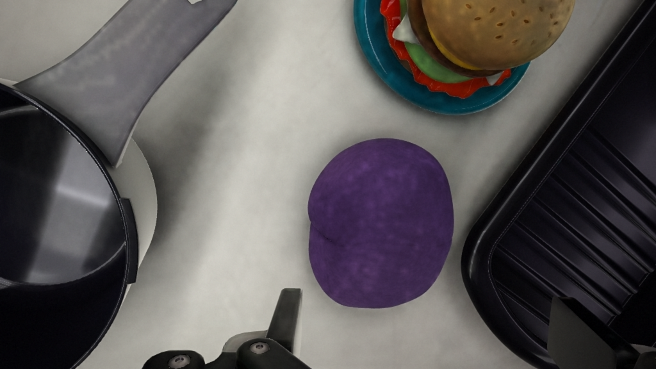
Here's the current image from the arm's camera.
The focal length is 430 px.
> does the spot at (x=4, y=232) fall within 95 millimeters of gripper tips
No.
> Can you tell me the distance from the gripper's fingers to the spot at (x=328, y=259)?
Estimated at 46 millimeters.
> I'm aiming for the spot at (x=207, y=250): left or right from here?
Left, that's it.
